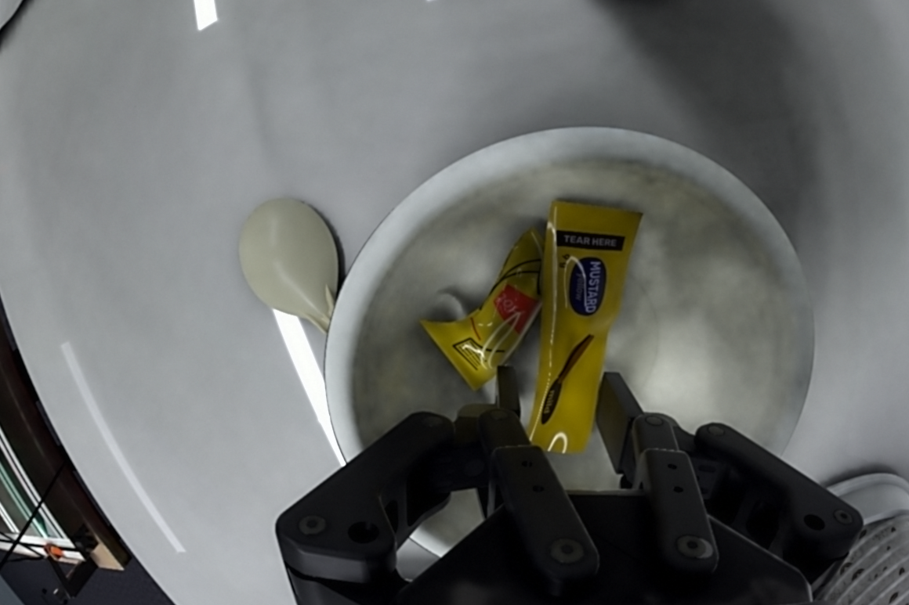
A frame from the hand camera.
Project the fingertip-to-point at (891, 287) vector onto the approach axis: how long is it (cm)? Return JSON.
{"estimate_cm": 0.6}
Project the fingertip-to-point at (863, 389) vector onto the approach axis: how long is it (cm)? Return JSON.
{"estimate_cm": 0.6}
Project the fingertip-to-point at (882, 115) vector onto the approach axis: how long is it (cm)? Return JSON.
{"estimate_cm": 0.7}
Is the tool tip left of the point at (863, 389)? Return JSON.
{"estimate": true}
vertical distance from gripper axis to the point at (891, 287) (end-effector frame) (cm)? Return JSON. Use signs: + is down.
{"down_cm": -4.4}
